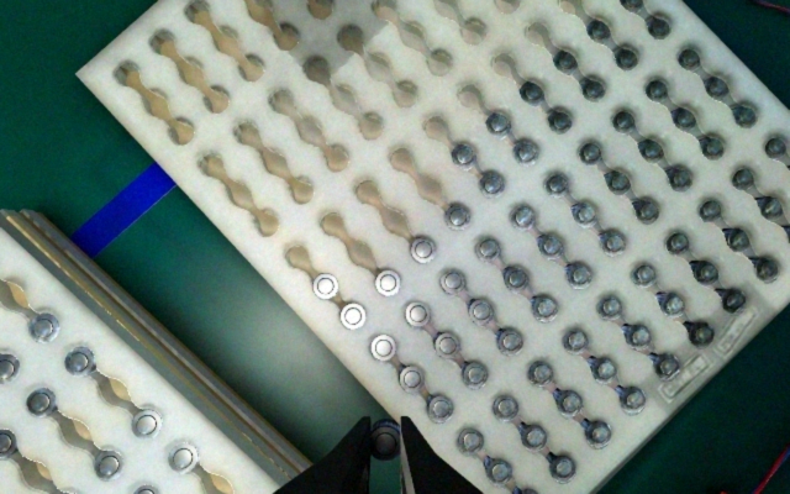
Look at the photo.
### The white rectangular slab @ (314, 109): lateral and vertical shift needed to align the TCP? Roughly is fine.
left 4 cm, then up 13 cm

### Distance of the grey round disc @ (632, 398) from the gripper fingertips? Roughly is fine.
12 cm

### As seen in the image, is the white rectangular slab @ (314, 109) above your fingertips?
yes

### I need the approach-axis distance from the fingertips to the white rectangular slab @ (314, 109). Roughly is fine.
5 cm

